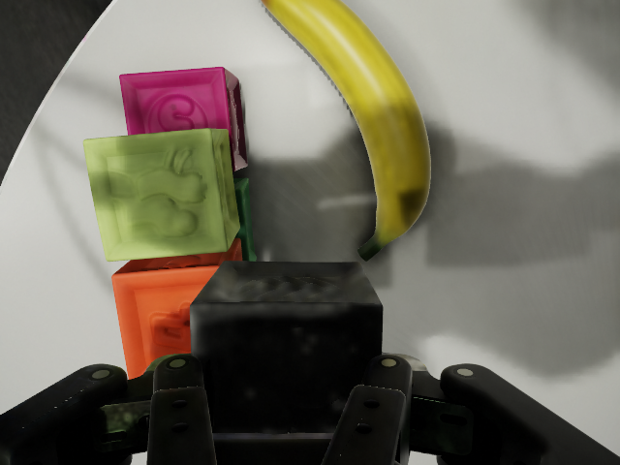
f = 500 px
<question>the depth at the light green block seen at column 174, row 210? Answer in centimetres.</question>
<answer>21.5 centimetres</answer>
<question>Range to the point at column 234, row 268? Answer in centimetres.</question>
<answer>18.6 centimetres</answer>
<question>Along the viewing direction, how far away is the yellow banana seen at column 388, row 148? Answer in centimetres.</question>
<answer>28.1 centimetres</answer>
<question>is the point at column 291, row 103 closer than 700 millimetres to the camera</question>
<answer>Yes</answer>
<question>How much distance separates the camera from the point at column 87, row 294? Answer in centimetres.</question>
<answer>33.3 centimetres</answer>
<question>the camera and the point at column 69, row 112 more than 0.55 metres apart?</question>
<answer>No</answer>
